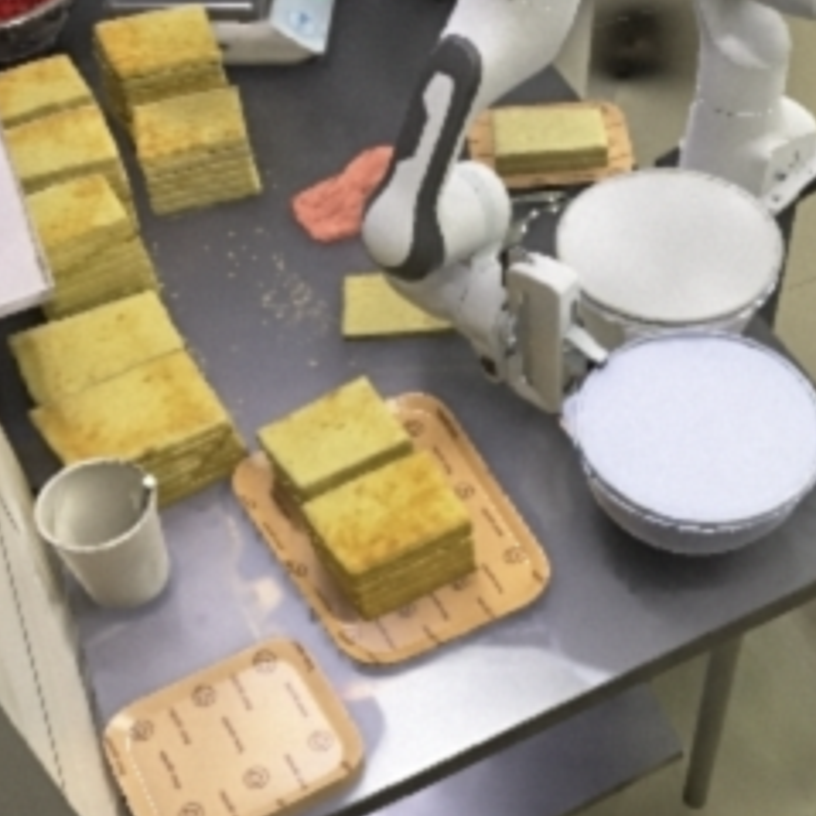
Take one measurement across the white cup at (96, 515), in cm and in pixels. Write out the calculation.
True size ≈ 15.3 cm
Endpoints: (87, 461), (113, 607)
Size in pixels = √((113 - 87)² + (607 - 461)²) = 148 px
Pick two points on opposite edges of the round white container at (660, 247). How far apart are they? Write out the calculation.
True size ≈ 26.9 cm
Endpoints: (556, 247), (785, 247)
Size in pixels = 785 - 556 = 229 px
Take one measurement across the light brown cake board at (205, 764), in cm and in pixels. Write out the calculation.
True size ≈ 21.1 cm
Endpoints: (130, 802), (337, 699)
Size in pixels = √((337 - 130)² + (802 - 699)²) = 231 px
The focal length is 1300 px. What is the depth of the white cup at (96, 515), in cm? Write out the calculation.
Distance from the camera = focal length · true size / size in pixels = 1300 · 15.3 / 148 = 134.4 cm
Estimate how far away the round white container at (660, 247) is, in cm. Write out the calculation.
Distance from the camera = focal length · true size / size in pixels = 1300 · 26.9 / 229 = 152.7 cm
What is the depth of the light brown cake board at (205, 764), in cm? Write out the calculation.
Distance from the camera = focal length · true size / size in pixels = 1300 · 21.1 / 231 = 118.7 cm
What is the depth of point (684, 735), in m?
2.198
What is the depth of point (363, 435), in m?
1.393
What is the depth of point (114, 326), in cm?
155.6
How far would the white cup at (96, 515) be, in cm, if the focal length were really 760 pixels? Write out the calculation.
Distance from the camera = focal length · true size / size in pixels = 760 · 15.3 / 148 = 78.6 cm
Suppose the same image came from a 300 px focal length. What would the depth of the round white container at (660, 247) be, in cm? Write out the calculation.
Distance from the camera = focal length · true size / size in pixels = 300 · 26.9 / 229 = 35.2 cm
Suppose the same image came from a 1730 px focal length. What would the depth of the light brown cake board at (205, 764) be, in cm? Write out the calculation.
Distance from the camera = focal length · true size / size in pixels = 1730 · 21.1 / 231 = 158.0 cm
